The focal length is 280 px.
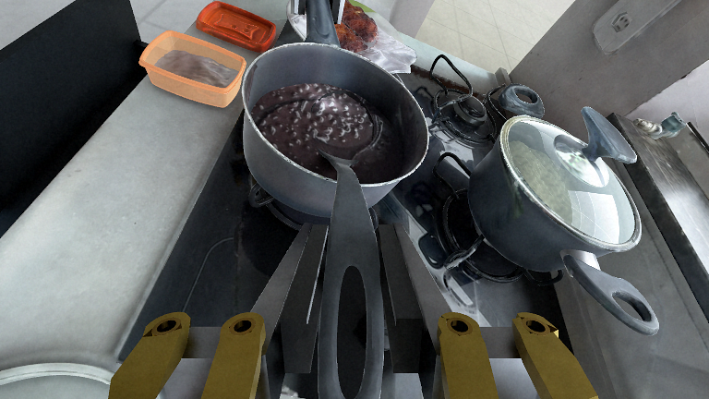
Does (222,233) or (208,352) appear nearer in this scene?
(208,352)

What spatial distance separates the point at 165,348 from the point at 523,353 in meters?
0.08

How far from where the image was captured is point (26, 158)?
17.43 inches

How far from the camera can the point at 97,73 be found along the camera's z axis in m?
0.53

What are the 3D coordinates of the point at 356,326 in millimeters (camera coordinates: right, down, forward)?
(2, 128, 288)

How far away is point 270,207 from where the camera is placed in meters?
0.31

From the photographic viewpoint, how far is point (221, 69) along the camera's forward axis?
39.0 cm

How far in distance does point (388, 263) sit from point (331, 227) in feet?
0.15

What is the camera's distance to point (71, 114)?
50.1cm

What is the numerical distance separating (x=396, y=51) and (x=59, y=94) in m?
0.55

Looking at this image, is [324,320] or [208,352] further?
[324,320]

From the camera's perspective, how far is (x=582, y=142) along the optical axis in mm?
289

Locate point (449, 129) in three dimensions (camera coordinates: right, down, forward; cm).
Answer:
(17.1, -12.6, 51.3)

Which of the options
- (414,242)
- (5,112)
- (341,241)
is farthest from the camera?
(5,112)

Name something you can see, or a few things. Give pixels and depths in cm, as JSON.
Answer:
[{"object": "orange plastic lid", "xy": [222, 23], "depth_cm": 45.0}, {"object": "orange plastic tub", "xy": [175, 71], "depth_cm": 36.0}, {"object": "grey bean pot", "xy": [306, 185], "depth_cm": 21.5}, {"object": "dark grey serving spoon", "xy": [358, 228], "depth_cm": 14.9}, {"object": "cookware", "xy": [541, 155], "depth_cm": 27.4}, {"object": "stove burner", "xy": [460, 111], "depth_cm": 51.0}]

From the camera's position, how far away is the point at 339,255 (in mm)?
131

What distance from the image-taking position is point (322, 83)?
1.022 ft

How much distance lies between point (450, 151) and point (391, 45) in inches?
7.65
